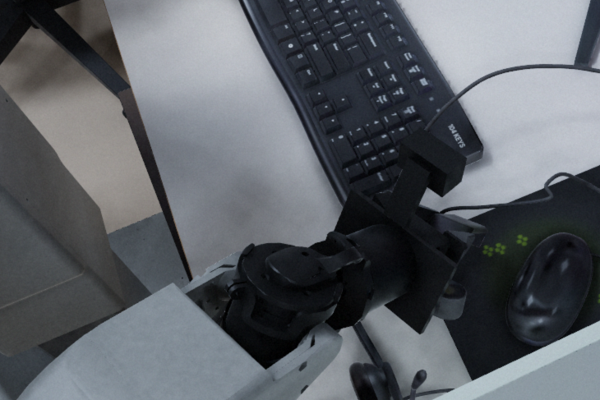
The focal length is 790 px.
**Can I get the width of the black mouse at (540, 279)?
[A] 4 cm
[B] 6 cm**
B

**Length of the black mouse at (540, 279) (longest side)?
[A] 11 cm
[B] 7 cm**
A

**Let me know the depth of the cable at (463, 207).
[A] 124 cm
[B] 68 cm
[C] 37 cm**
B

